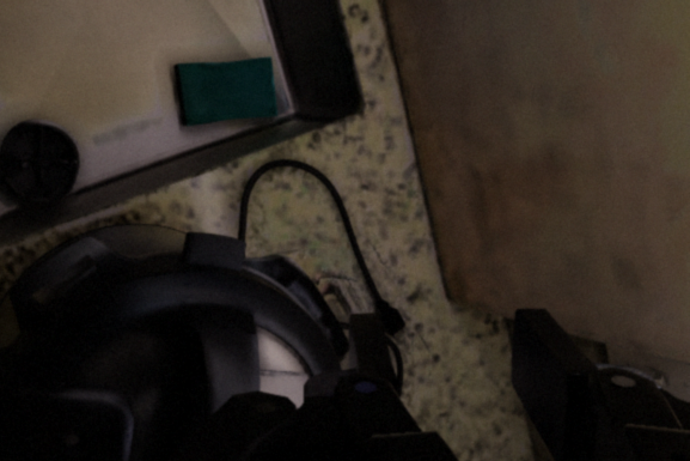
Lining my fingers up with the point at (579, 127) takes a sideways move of 18.9 cm to the right.
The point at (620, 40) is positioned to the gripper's right.
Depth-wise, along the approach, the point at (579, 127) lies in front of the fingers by 39.4 cm.
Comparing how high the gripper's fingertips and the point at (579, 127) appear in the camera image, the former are lower.
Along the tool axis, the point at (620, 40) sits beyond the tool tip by 35.5 cm.
